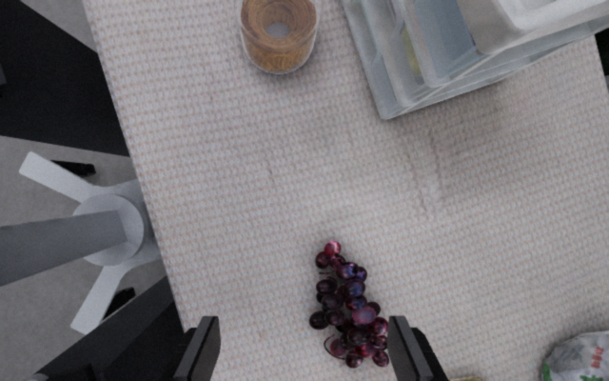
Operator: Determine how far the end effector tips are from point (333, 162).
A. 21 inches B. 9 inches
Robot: B
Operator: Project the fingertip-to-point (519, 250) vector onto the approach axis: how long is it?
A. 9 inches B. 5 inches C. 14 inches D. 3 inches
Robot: A
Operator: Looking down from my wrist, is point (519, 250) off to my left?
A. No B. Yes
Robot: A
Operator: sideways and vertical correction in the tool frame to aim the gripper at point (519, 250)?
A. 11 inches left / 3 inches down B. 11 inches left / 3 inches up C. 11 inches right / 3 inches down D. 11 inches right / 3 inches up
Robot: C
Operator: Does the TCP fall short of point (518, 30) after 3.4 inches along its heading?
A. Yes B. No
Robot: B
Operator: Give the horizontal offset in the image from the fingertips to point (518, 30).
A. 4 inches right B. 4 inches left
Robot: A
